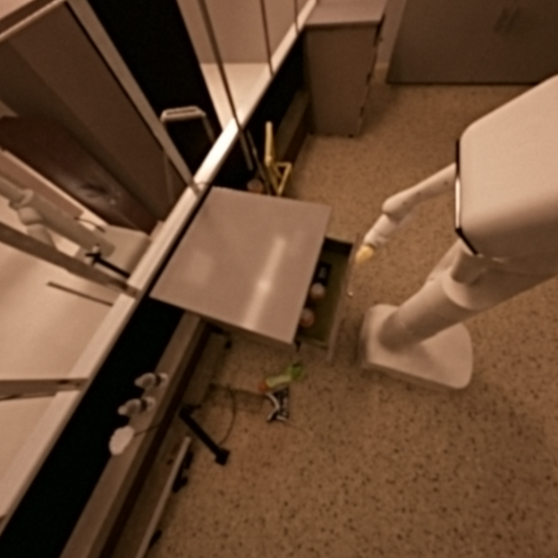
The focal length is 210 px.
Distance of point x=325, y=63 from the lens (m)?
around 1.81 metres
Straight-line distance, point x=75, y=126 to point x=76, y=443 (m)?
around 1.71 metres
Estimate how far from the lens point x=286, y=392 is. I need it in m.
around 1.37 metres
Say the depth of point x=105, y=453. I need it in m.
around 0.97 metres
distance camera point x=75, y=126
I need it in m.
around 1.31 metres
